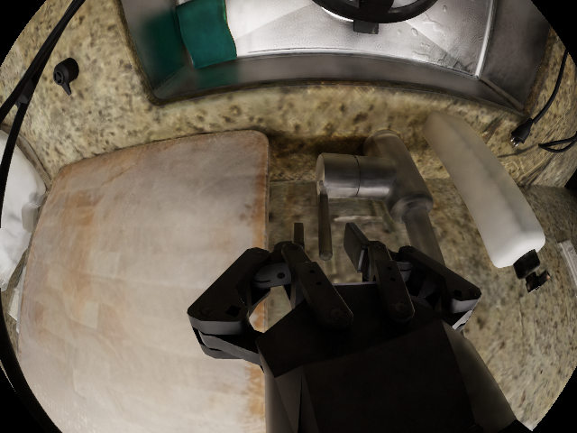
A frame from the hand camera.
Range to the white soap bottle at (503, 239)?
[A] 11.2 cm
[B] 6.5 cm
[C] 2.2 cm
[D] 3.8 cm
A
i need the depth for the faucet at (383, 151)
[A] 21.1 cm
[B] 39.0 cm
A
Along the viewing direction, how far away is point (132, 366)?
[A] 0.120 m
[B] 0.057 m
A
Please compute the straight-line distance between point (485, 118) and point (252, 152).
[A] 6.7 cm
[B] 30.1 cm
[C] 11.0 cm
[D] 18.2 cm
B
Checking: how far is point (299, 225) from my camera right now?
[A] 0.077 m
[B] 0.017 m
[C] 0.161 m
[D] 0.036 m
C
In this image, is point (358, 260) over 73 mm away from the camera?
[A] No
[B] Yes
B
